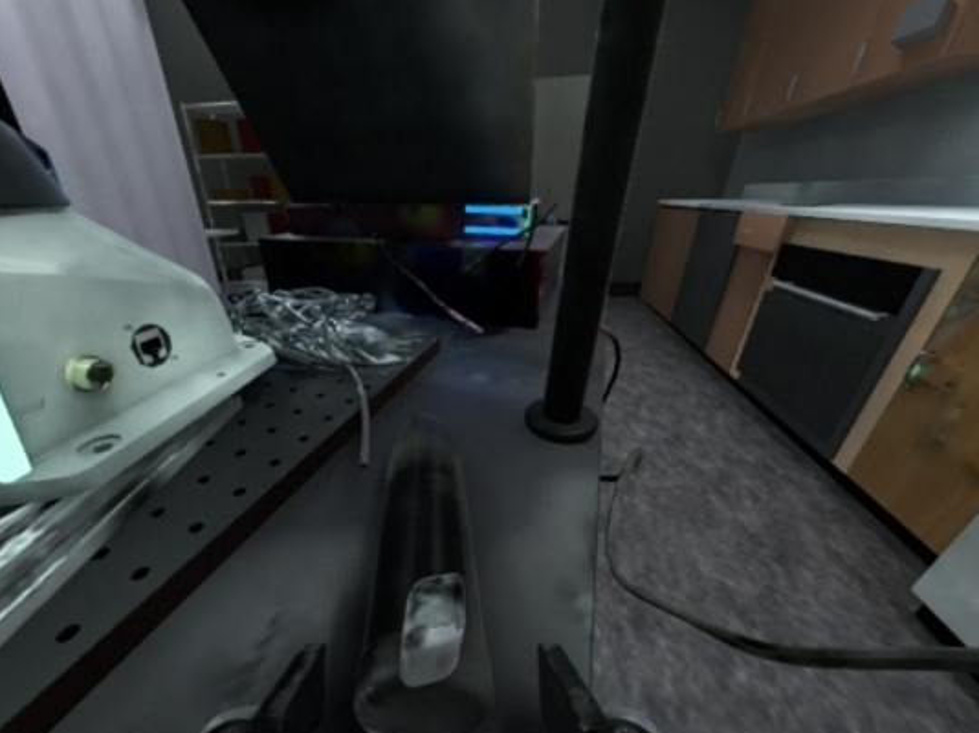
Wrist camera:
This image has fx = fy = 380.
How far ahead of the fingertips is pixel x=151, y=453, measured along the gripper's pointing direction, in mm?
It's 54 mm.
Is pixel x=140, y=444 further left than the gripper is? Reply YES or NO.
YES.
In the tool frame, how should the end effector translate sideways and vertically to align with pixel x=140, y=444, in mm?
Move 139 mm to the left and 74 mm up.
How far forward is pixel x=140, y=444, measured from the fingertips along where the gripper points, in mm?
43 mm or so.
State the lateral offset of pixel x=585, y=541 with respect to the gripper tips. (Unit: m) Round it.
Approximately 0.08 m to the right.
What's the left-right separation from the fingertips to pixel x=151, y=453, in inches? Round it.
Looks like 6 in to the left.
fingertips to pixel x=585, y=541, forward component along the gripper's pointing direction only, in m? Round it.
0.06 m or so.
